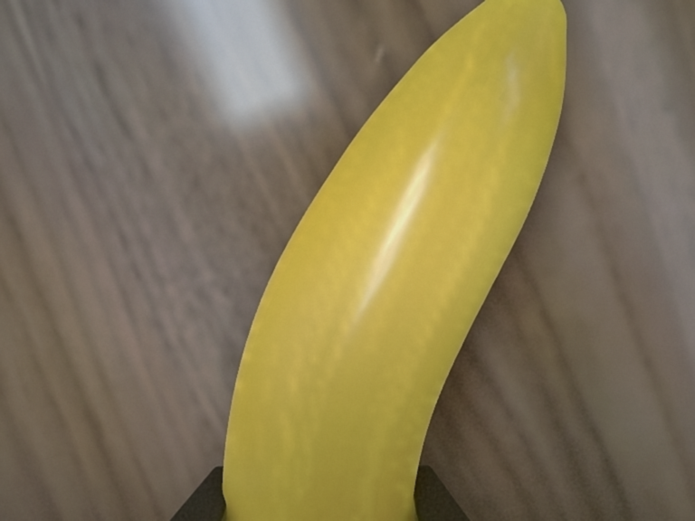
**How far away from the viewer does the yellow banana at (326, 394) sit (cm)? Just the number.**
10.7

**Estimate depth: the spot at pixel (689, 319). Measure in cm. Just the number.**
14.8

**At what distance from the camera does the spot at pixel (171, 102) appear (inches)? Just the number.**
5.6

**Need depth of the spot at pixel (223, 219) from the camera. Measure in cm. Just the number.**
14.6

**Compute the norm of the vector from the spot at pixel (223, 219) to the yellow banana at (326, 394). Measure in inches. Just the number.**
2.1

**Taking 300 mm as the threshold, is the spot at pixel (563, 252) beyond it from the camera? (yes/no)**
no

